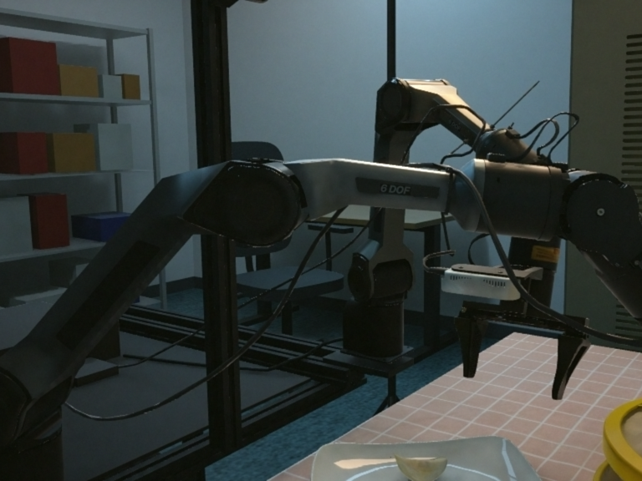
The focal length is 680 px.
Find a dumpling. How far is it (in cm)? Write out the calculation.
Location: (412, 469)
Edge pixels: (398, 466), (444, 469)
Size in pixels = sqrt((444 - 398)^2 + (469 - 466)^2) = 46 px
Actual size ≈ 5.0 cm
Depth = focal length * actual size / size in pixels = 680 * 5.0 / 46 = 73.9 cm
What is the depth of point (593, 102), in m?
1.419
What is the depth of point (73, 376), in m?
0.623
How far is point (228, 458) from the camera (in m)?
2.429
